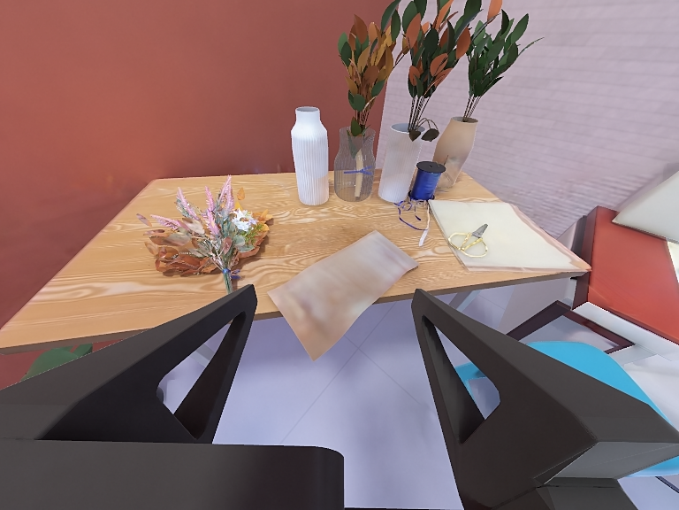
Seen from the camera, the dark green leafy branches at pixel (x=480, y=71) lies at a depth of 51.5 centimetres.
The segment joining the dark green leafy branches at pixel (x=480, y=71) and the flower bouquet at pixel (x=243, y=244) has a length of 72.3 centimetres.
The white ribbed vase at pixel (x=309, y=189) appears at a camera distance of 59.4 centimetres.
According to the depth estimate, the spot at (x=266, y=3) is 73.3 centimetres from the camera.
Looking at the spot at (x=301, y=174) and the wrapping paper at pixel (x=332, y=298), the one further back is the spot at (x=301, y=174).
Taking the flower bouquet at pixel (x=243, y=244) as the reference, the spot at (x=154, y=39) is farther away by 17.3 centimetres.
